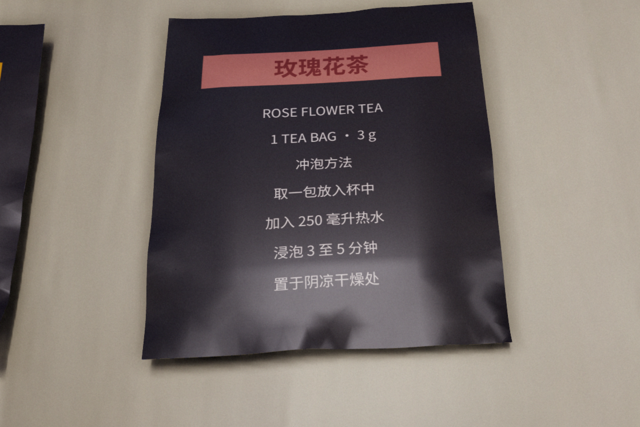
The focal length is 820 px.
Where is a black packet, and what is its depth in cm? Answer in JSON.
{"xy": [310, 234], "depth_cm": 18.7}
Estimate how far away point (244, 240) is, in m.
0.19
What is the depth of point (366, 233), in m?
0.19
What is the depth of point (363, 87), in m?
0.20
